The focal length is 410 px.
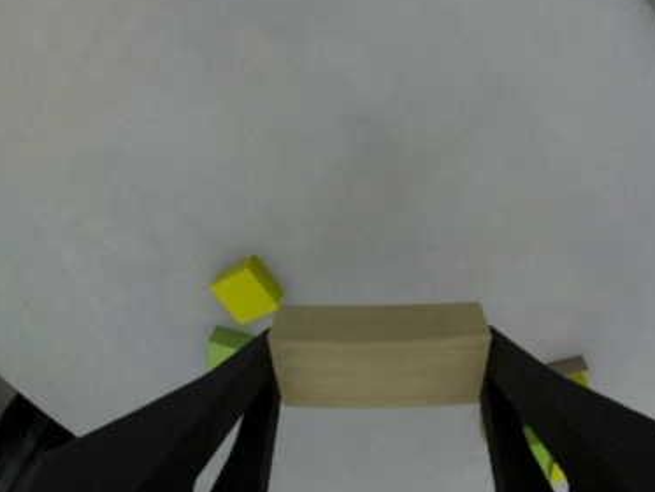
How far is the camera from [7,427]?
37.1 centimetres

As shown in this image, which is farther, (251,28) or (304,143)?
(304,143)

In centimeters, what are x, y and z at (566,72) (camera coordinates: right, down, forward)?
(10.7, -7.7, 15.3)

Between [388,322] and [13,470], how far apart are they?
517mm

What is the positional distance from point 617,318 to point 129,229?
11.92 inches

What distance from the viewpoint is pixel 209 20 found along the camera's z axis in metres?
0.16

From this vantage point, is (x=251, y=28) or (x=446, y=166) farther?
(x=446, y=166)

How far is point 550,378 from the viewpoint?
7.1 cm

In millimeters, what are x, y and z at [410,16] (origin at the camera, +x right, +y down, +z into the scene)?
(33, -96, 152)

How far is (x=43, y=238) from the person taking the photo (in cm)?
23.7

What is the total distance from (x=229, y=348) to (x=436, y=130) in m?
0.16

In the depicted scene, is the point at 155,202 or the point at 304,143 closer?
the point at 304,143

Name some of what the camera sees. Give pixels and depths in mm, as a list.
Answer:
- plain wooden block (378,343): 100 mm
- small yellow block (244,299): 215 mm

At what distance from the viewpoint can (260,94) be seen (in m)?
0.18

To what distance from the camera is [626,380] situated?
0.24 metres

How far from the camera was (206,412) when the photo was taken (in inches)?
2.66

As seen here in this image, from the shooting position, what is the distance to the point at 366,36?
0.521ft

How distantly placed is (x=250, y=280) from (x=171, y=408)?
0.14 m
